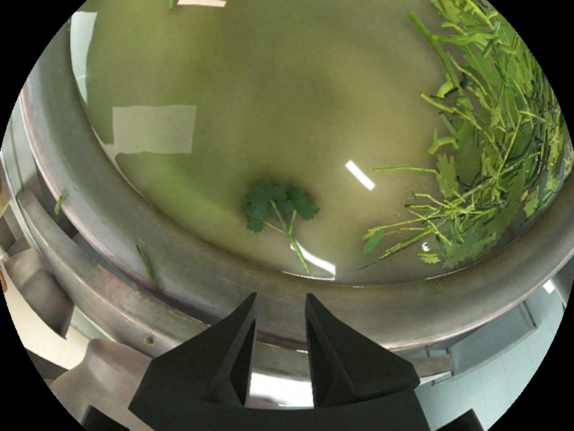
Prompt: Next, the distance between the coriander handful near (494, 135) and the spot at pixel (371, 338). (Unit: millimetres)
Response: About 187mm.

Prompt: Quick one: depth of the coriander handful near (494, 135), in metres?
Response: About 0.076m.

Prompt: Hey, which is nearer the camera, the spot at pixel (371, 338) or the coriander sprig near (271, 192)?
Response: The coriander sprig near (271, 192).

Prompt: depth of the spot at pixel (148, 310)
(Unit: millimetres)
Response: About 112mm.

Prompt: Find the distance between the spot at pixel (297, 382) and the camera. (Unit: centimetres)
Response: About 11.2cm.

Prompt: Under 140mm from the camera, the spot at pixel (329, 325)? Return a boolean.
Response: True

